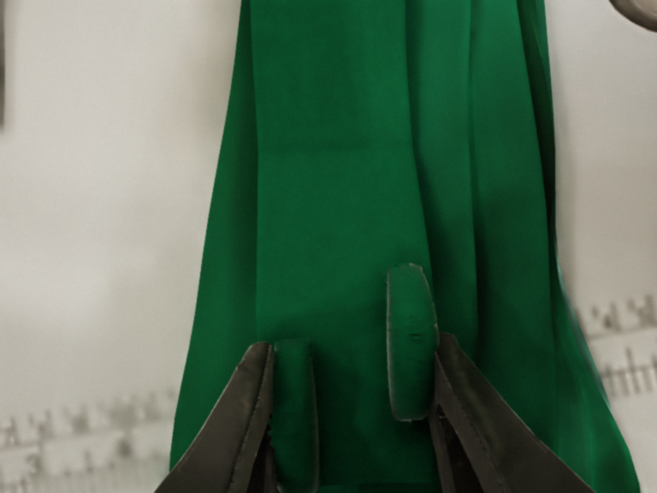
What's the range from the camera to the surface at column 227, row 114? Answer: 134 millimeters
How far is the green strip near column 337, row 129 from me, looking through this camera? Answer: 120 millimeters
Camera-to-surface at column 501, row 323 range? Answer: 122 millimeters
What's the depth to the surface at column 402, row 129? Answer: 120 millimeters
Find the distance between the surface at column 546, row 111 and the camera. Answer: 123 millimeters
The surface at column 416, row 210 is how far from the camera? Answer: 114 millimeters
